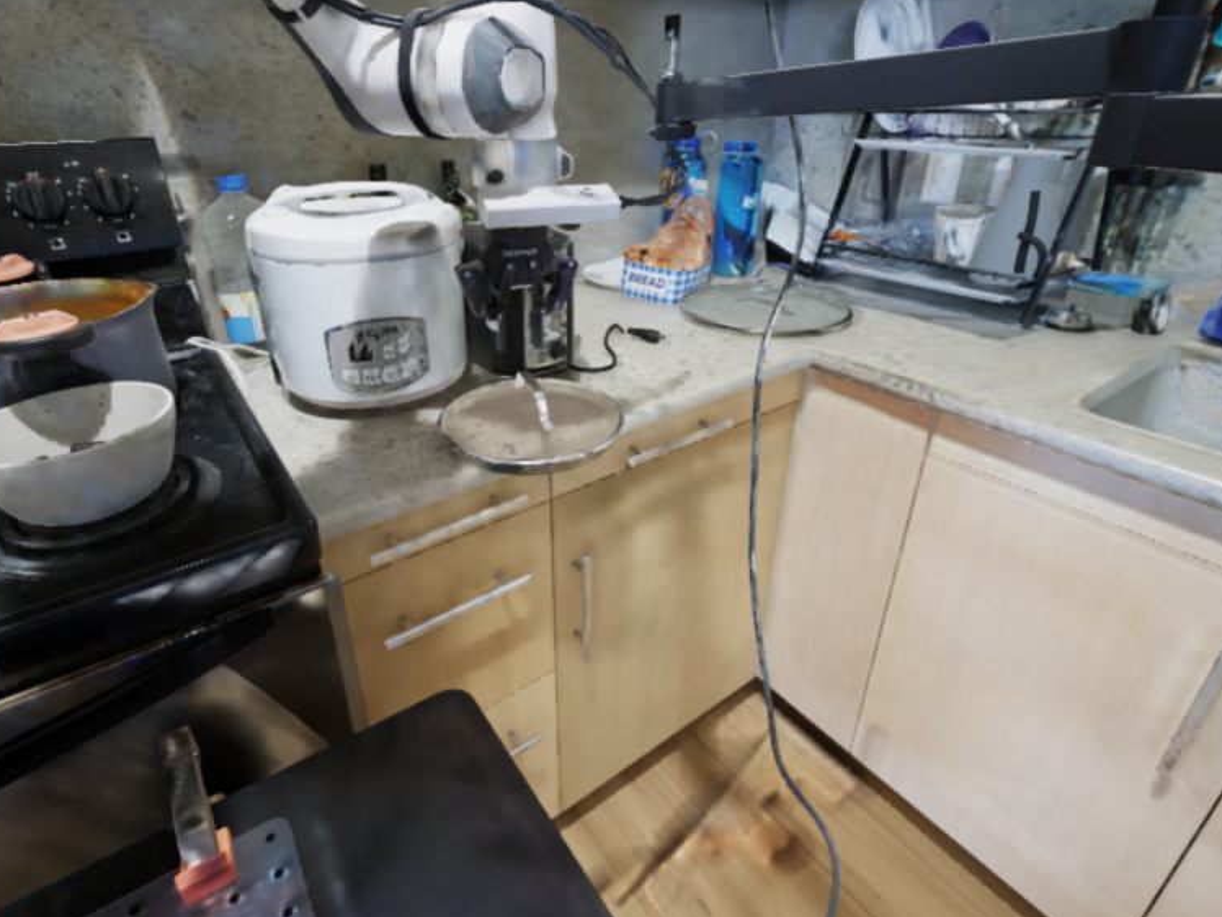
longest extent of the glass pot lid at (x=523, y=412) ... 8.8 in
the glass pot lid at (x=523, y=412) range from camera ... 30.0 in
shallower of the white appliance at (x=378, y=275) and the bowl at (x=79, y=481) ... the bowl
